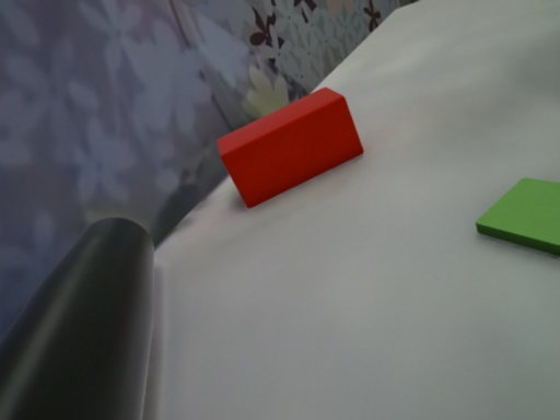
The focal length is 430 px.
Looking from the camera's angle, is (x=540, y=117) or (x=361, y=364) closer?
(x=361, y=364)

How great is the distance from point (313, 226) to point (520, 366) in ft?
0.296

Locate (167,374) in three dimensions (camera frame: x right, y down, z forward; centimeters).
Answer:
(-3.4, 4.9, 12.9)

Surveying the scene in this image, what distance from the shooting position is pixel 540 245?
109 mm

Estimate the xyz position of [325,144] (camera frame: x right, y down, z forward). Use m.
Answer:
(0.021, -0.030, 0.196)

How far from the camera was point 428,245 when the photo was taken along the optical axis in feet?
0.431

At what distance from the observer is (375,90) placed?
27.4 centimetres

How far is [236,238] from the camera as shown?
18.4 centimetres

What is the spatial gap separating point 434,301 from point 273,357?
0.150 feet

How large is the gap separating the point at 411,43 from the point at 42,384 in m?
0.332

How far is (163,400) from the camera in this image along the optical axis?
0.121 metres

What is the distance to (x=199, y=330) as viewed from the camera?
0.463ft

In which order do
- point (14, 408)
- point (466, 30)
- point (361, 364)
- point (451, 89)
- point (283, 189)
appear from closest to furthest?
point (14, 408)
point (361, 364)
point (283, 189)
point (451, 89)
point (466, 30)

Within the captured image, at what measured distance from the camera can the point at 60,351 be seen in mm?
95

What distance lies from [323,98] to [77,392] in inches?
6.04

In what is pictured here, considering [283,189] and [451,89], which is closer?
[283,189]

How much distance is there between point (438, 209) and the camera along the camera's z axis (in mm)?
144
